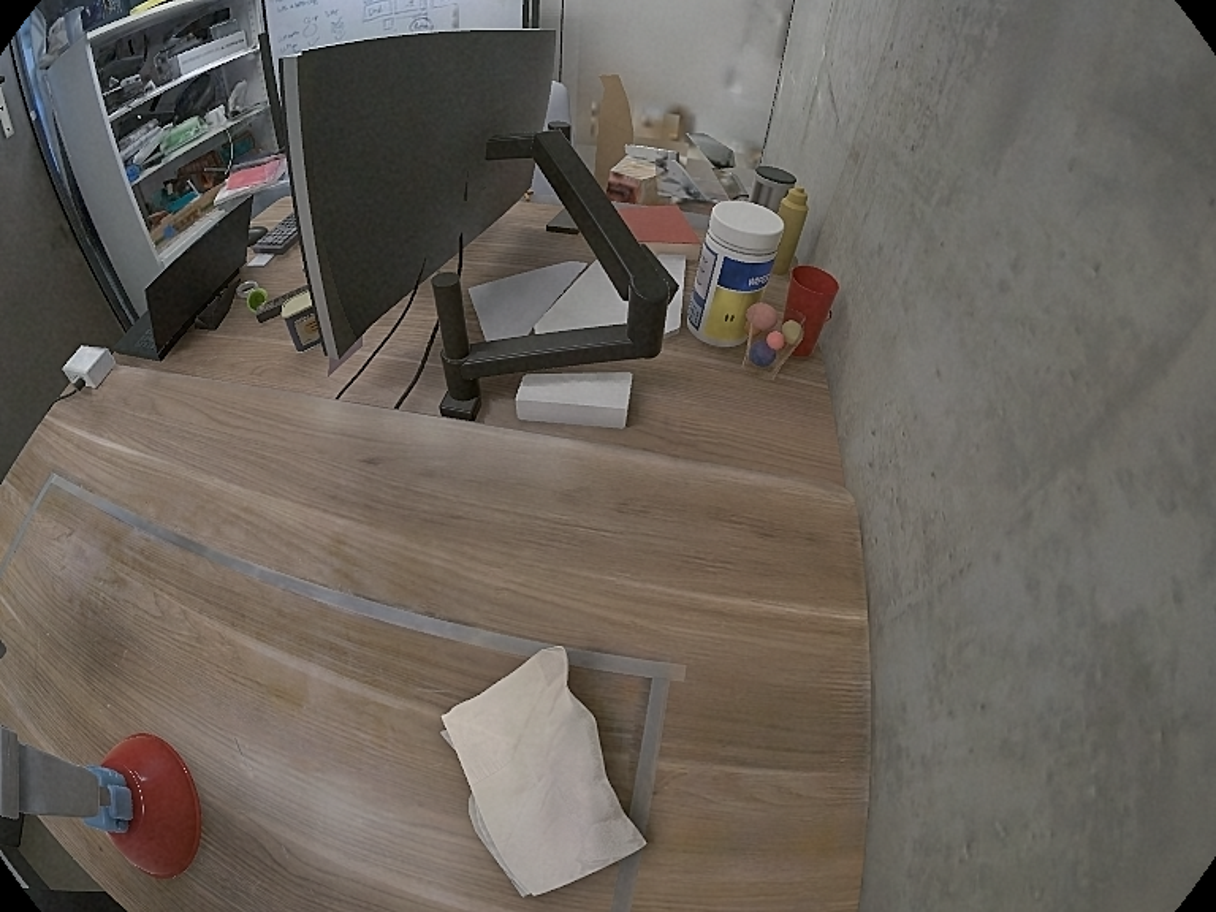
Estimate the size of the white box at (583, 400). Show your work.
Physical span ≈ 14.4 cm
Edges: (516, 400), (628, 400)
Apparent span = 628 − 516 = 112 px
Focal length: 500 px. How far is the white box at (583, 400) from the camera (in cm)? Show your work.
Distance = focal length × physical span ÷ apparent span = 500 × 14.4 ÷ 112 = 64.3 cm
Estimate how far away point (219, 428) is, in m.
0.57
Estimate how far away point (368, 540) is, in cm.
49.7
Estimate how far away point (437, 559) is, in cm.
49.2
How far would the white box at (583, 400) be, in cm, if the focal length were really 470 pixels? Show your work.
Distance = focal length × physical span ÷ apparent span = 470 × 14.4 ÷ 112 = 60.4 cm
